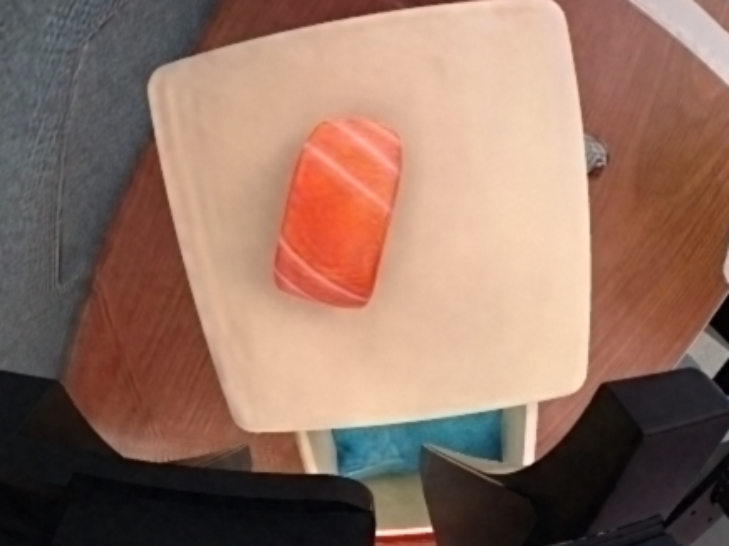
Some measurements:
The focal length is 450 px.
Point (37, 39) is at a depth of 0.121 m.
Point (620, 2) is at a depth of 0.197 m.
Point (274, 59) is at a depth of 0.129 m.
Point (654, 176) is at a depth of 0.230 m.
